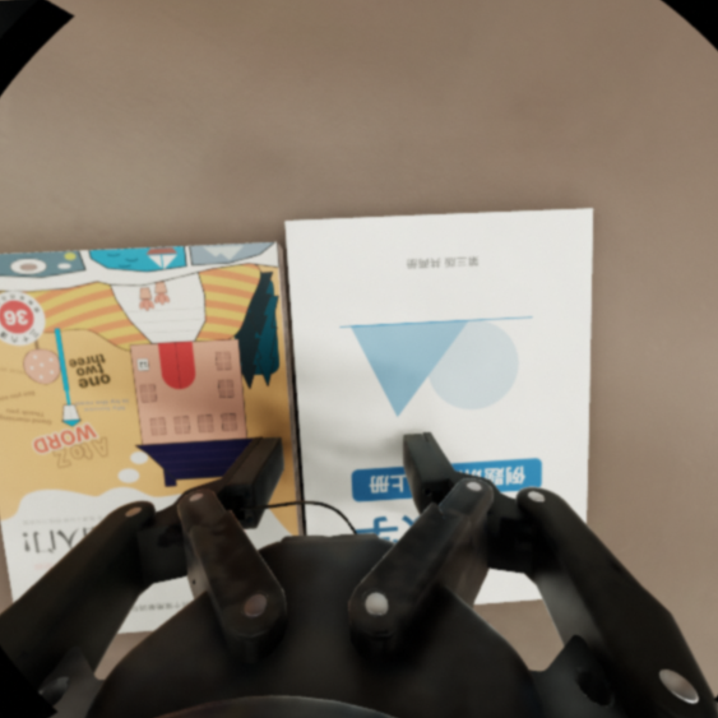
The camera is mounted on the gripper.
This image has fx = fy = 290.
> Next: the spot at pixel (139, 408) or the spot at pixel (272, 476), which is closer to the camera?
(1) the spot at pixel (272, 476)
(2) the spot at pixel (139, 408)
1
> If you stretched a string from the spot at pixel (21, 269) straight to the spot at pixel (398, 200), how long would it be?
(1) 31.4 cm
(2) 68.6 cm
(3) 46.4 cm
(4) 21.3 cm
4
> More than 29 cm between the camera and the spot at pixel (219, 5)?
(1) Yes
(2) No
2
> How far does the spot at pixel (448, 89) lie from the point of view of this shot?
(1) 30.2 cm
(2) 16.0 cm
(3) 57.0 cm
2
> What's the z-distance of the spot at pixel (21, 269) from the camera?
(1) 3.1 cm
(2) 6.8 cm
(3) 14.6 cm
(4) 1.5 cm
3
